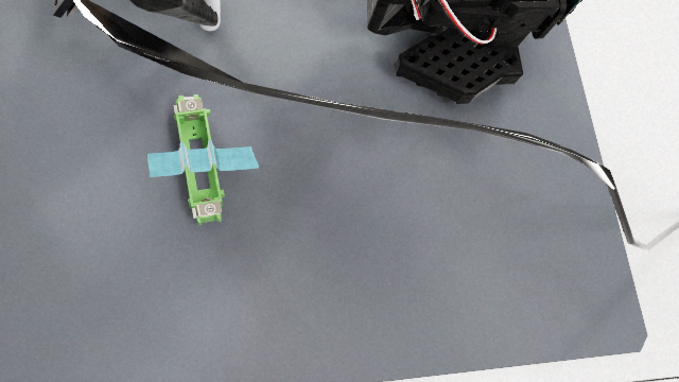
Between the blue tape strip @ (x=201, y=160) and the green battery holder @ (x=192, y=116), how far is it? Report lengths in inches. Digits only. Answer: 1.2
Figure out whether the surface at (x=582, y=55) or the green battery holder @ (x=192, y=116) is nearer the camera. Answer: green battery holder @ (x=192, y=116)
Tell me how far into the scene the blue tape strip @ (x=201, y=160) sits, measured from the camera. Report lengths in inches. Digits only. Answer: 17.5
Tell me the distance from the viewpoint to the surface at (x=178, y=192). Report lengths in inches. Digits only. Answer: 17.3
